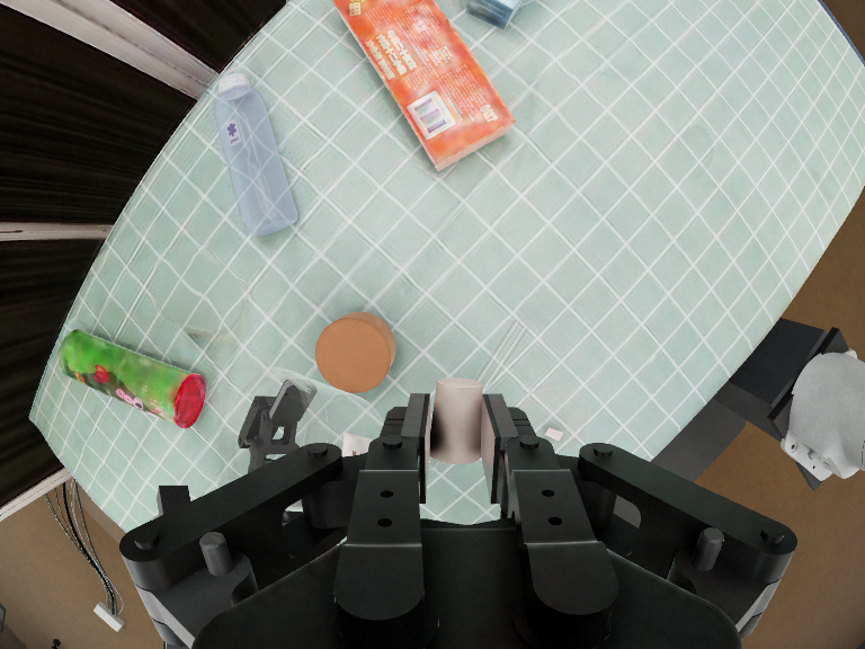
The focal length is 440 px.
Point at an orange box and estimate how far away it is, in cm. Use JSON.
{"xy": [449, 115], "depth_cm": 37.2}
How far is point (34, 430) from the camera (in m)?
0.537
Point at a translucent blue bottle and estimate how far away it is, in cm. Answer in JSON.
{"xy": [248, 168], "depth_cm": 38.8}
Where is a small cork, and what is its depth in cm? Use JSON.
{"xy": [448, 427], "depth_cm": 14.4}
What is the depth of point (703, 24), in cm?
38.7
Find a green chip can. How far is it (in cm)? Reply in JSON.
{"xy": [105, 375], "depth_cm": 42.3}
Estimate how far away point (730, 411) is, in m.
1.037
